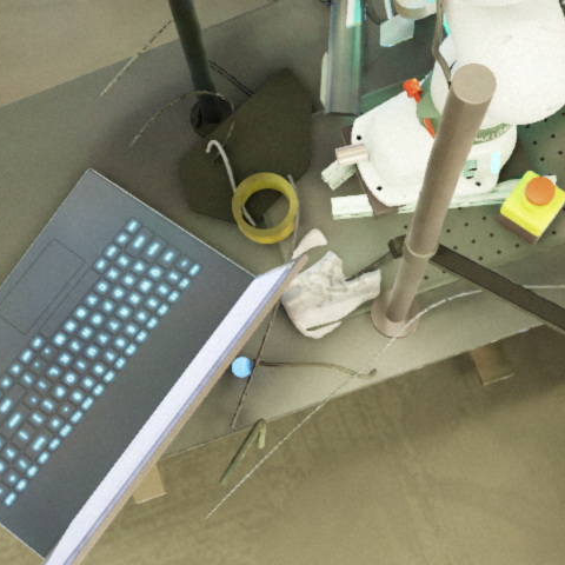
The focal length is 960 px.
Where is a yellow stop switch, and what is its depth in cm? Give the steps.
Location: (533, 206)
Endpoints: (511, 191), (550, 221)
Size in pixels = √((550 - 511)² + (221 - 191)²) = 49 px
Physical size ≈ 6.3 cm
Depth = focal length × physical size / size in pixels = 960 × 6.3 / 49 = 123.4 cm
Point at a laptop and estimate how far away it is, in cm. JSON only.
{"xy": [19, 380], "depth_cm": 136.8}
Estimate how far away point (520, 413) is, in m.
2.10
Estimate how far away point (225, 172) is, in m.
1.41
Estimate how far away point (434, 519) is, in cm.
208.2
